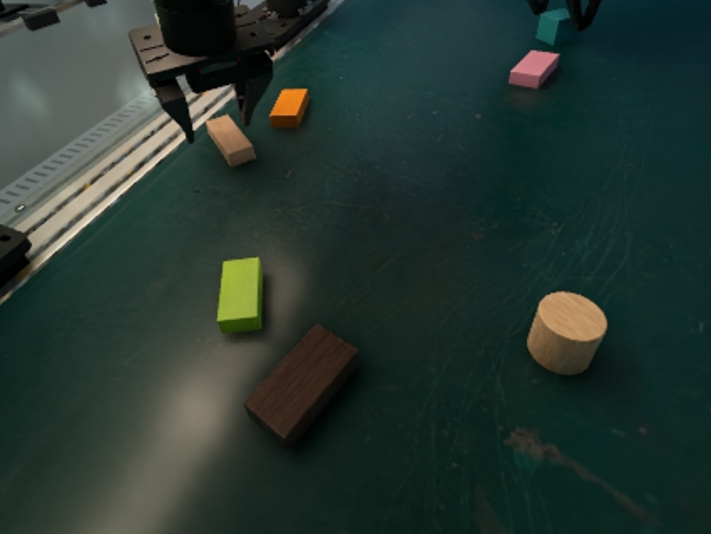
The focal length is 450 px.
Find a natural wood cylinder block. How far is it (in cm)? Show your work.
Position in the image: (564, 320)
Endpoints: (554, 371), (580, 294)
Size in pixels = √((580 - 554)² + (371 - 294)²) = 81 px
Real size ≈ 4.0 cm
Distance from the camera = focal length × real size / size in pixels = 450 × 4.0 / 81 = 22.2 cm
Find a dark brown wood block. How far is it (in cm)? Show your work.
Position in the image: (291, 402)
Endpoints: (262, 429), (342, 341)
Size in pixels = √((342 - 262)² + (429 - 341)²) = 119 px
Real size ≈ 5.9 cm
Distance from the camera = focal length × real size / size in pixels = 450 × 5.9 / 119 = 22.3 cm
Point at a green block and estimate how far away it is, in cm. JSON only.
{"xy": [248, 305], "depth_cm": 27.1}
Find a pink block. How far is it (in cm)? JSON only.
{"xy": [521, 76], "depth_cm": 45.4}
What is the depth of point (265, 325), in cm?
27.5
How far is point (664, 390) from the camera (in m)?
0.22
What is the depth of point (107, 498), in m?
0.21
